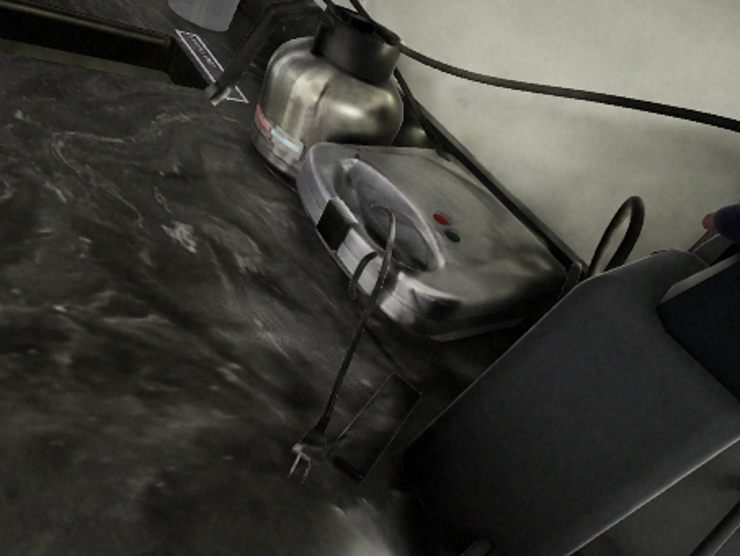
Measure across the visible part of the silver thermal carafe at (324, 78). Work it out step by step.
Actual size ≈ 16.9 cm
Opposite edges: (259, 156), (362, 34)
Apparent size = sqrt((362 - 259)^2 + (156 - 34)^2) = 160 px
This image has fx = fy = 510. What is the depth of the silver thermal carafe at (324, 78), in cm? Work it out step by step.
Depth = focal length * actual size / apparent size = 510 * 16.9 / 160 = 53.9 cm
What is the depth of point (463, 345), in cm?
50.0
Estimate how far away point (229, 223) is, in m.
0.468
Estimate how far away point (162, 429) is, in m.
0.299
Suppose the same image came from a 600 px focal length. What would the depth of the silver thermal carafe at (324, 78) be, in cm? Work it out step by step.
Depth = focal length * actual size / apparent size = 600 * 16.9 / 160 = 63.4 cm
